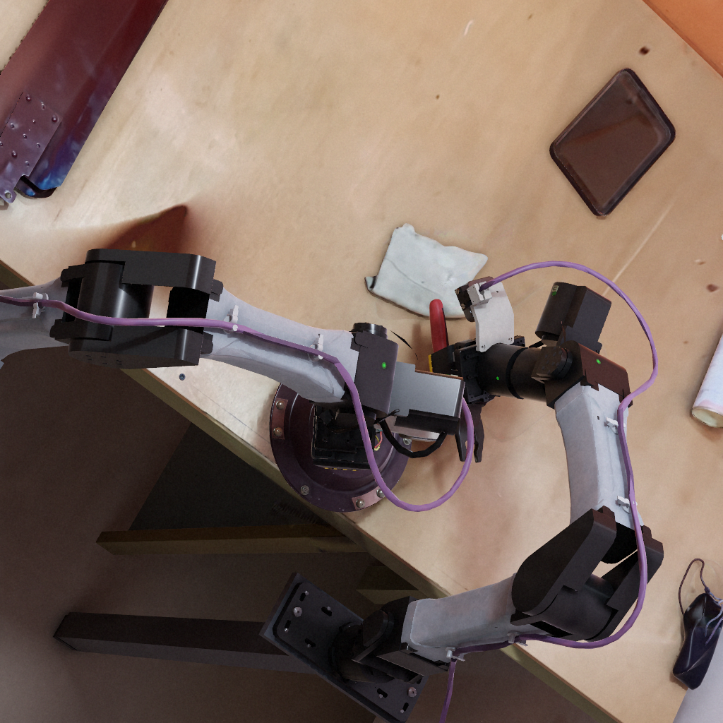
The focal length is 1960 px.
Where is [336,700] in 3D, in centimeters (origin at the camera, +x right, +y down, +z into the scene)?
(-4.0, 53.8, 311.6)

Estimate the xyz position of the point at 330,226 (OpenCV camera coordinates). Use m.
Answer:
(-0.035, -0.155, 2.251)

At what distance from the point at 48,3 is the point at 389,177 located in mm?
457

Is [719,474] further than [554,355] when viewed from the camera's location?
Yes

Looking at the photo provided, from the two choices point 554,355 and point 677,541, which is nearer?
point 554,355

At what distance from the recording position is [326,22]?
2273 mm

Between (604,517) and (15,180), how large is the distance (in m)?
0.702

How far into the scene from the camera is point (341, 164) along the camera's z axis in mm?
2266

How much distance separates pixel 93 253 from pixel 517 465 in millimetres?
833

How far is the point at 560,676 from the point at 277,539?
38.8 cm

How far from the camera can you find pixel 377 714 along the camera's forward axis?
222.0cm

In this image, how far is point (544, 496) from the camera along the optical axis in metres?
2.375

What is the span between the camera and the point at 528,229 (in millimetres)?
2398

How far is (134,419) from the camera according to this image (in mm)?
2978

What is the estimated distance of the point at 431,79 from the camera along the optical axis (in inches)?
92.22

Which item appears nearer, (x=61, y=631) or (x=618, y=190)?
(x=618, y=190)

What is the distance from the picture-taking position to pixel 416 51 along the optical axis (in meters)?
2.335

